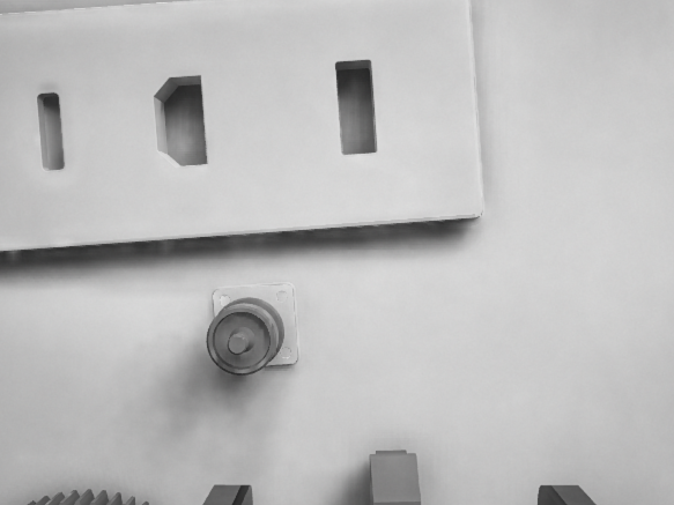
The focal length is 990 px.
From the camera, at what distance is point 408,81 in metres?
0.21

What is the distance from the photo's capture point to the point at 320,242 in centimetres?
21.7

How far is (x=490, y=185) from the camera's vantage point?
0.22 m

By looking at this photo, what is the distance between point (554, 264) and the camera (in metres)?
0.22

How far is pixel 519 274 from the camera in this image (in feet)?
0.71

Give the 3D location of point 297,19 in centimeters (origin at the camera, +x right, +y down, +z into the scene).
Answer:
(-0.8, -4.9, 20.8)

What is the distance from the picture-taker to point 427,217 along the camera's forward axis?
0.684 feet

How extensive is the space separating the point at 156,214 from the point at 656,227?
108mm

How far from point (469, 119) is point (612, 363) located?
2.46 inches

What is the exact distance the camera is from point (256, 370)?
19.1 centimetres

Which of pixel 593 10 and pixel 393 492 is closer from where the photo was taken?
pixel 393 492

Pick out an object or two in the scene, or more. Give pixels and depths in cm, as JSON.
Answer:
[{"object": "gray stepped cylinder", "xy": [256, 321], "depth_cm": 19.3}]

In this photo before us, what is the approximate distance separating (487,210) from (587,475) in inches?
2.47

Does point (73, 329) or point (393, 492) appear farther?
point (73, 329)

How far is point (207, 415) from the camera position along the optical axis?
218 millimetres

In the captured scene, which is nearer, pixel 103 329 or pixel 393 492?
pixel 393 492

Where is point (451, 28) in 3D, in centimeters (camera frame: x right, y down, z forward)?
(2.4, -4.7, 20.7)

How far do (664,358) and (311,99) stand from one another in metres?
0.10
